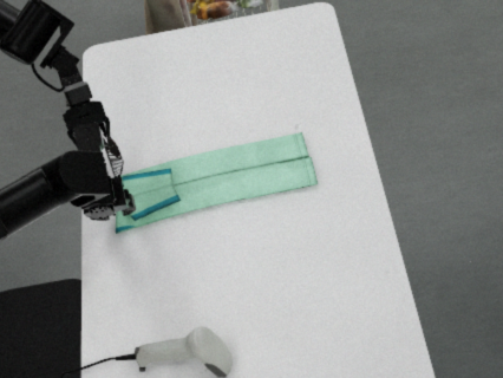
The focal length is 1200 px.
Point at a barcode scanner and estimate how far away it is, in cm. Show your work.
Position in the image: (207, 349)
Edges: (139, 346), (232, 353)
Size in the image = √((232 - 139)² + (353 - 346)²) = 93 px
Real size ≈ 16.0 cm
Depth = focal length · real size / size in the image = 1200 · 16.0 / 93 = 206.5 cm
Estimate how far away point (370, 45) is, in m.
3.88
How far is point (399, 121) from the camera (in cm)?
359.3
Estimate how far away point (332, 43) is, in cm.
268.2
